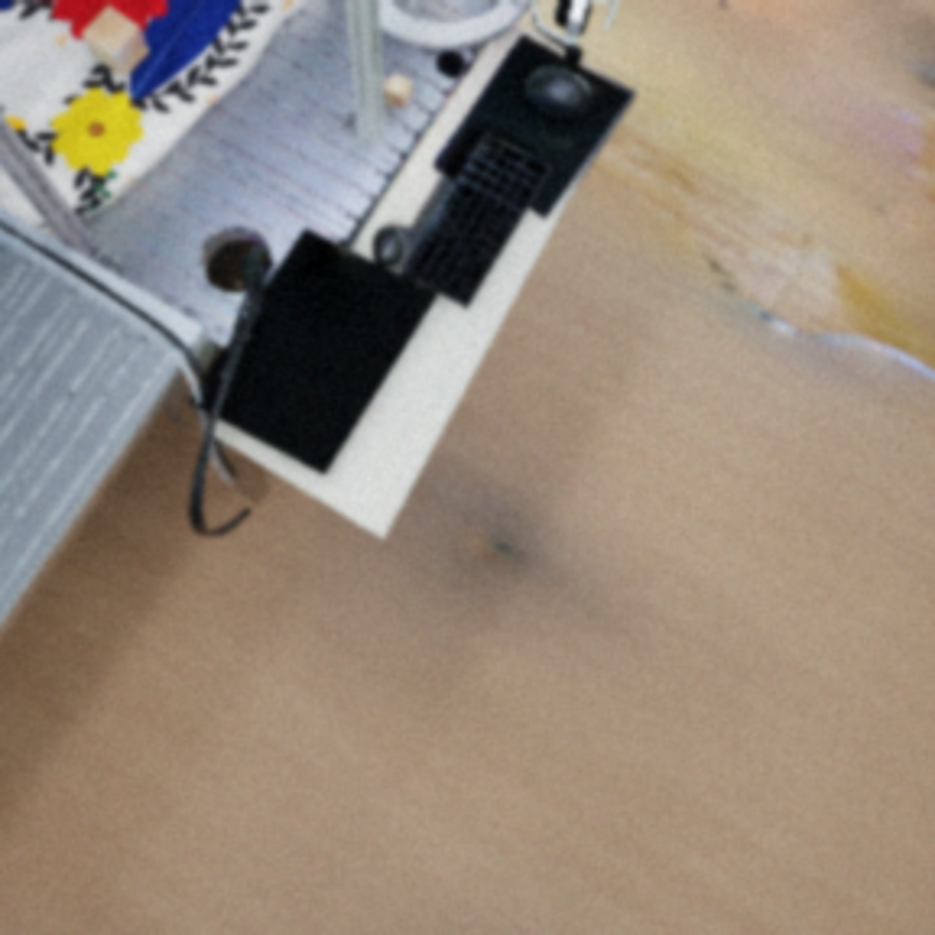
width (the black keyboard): 0.1 m
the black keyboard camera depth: 1.5 m
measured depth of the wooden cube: 1.5 m
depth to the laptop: 1.5 m
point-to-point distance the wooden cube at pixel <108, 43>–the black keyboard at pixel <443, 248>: 0.6 m
